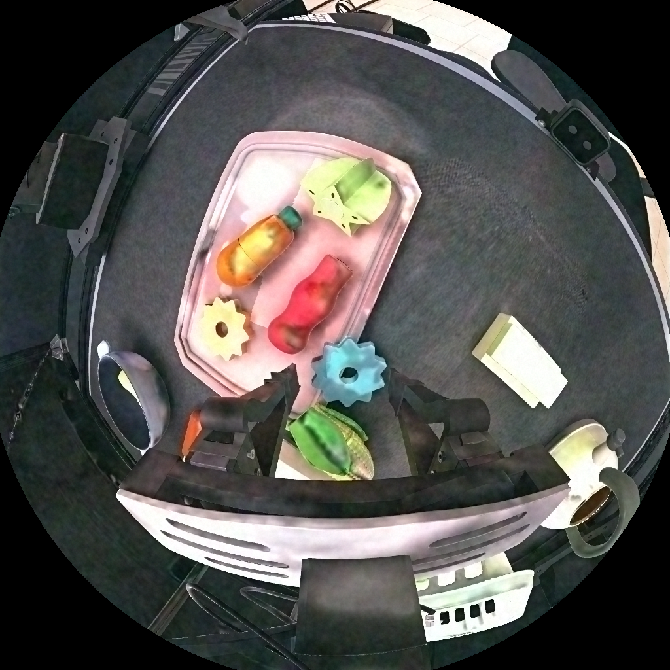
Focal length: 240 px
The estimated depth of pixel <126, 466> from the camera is 301 mm.
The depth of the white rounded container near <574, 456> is 115 mm.
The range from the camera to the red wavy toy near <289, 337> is 150 mm.
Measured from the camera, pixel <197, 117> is 158 mm away.
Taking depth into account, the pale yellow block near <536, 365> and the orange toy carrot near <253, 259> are 197 mm apart.
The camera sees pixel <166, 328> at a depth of 211 mm.
